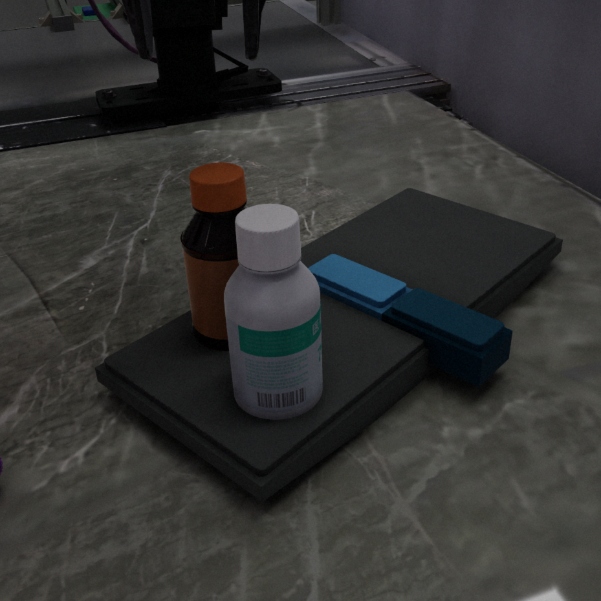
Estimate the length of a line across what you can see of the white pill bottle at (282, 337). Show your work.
Real size ≈ 4.3 cm
Edges: (228, 342), (321, 335)
Apparent size = √((321 - 228)² + (342 - 335)²) = 93 px
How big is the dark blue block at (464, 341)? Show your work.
Real size ≈ 6.8 cm
Edges: (390, 306), (505, 361)
Apparent size = √((505 - 390)² + (361 - 306)²) = 127 px
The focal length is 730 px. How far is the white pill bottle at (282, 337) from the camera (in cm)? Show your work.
Distance = focal length × real size / apparent size = 730 × 4.3 / 93 = 33.8 cm
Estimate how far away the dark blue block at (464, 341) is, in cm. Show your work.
Distance = focal length × real size / apparent size = 730 × 6.8 / 127 = 39.1 cm
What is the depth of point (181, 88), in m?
0.779
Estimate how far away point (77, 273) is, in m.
0.521
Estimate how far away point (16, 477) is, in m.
0.356
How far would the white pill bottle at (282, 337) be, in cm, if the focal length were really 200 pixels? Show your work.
Distance = focal length × real size / apparent size = 200 × 4.3 / 93 = 9.2 cm
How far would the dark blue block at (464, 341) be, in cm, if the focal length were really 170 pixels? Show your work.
Distance = focal length × real size / apparent size = 170 × 6.8 / 127 = 9.1 cm
